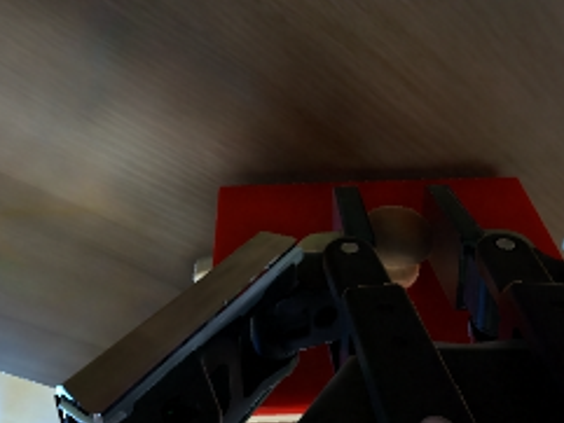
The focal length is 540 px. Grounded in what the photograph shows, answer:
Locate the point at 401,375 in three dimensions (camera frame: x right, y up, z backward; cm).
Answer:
(1.7, -2.4, -8.2)

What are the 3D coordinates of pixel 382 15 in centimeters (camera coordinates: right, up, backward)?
(3.2, 6.3, -16.6)

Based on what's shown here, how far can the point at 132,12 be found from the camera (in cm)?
16.3

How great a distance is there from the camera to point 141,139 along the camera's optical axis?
0.201m

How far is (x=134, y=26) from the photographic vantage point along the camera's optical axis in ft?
0.546

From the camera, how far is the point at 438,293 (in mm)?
169

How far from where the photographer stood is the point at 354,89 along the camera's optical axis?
186 mm

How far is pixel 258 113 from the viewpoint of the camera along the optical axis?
19.3 centimetres

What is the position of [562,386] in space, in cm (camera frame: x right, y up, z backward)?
(4.1, -2.5, -8.1)

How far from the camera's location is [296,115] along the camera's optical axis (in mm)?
194

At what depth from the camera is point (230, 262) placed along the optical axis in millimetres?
112

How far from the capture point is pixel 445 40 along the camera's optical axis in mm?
173
